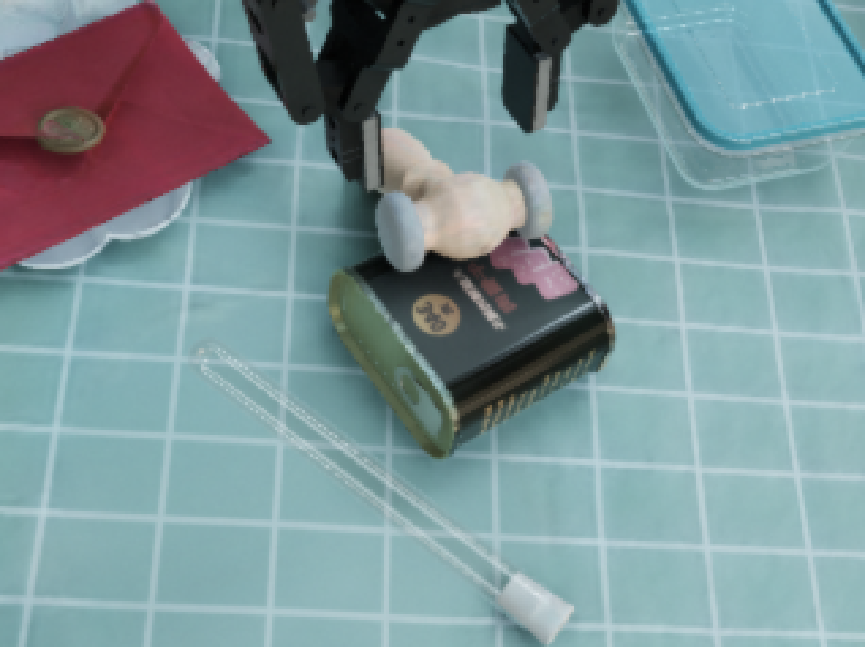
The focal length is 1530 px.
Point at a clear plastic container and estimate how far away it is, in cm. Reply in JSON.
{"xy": [678, 131], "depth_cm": 78.7}
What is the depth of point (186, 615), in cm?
62.9
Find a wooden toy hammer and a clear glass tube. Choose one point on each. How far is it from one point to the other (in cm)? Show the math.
Wooden toy hammer: at (474, 202), depth ≈ 66.5 cm
Clear glass tube: at (480, 558), depth ≈ 64.4 cm
Offset in the image plane ≈ 15.0 cm
Depth offset = 66.5 − 64.4 = 2.1 cm
Straight-line distance = √(offset in the image plane² + depth offset²) = √(15.0² + 2.1²) = 15.1 cm
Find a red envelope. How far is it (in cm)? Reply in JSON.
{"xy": [61, 148], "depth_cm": 71.3}
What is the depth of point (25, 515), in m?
0.640
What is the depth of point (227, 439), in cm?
67.7
